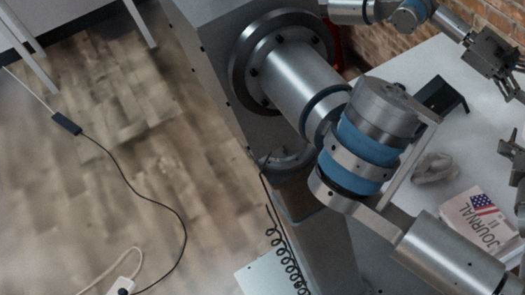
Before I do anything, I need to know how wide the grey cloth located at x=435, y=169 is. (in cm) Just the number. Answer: 12
